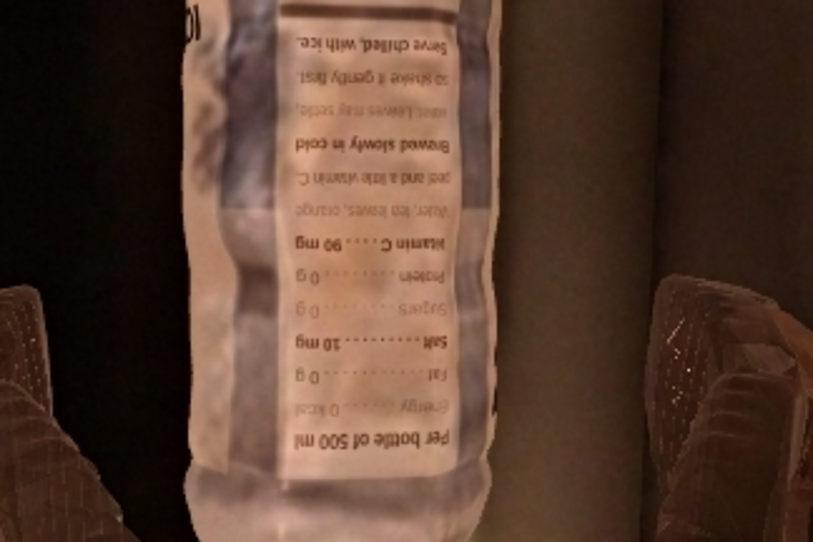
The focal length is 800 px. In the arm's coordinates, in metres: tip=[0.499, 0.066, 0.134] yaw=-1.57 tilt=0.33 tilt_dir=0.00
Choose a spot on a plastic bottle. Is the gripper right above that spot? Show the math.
Plastic bottle: at (385, 116)
Going straight down, the gripper lands at: (337, 279)
Error right in the image ~ 0.007 m
Error up in the image ~ 0.035 m
Image right, in the arm's axes = (cos(yaw), sin(yaw)) = (cos(-1.57), sin(-1.57)) = (0.001, -1.000)
Image up, in the arm's axes = (-sin(yaw), cos(yaw)) = (1.000, 0.001)
Move = error right * image right + error up * image up = 0.007 * (0.001, -1.000) + 0.035 * (1.000, 0.001) = (0.035, -0.007) m
Target = tip + move = (0.499, 0.066) + (0.035, -0.007) = (0.534, 0.059) m
Distance to move = sqrt(0.035**2 + (-0.007)**2) = 0.036 m
Lined up (within 0.02 m)? 0.036 >= 0.02, so no
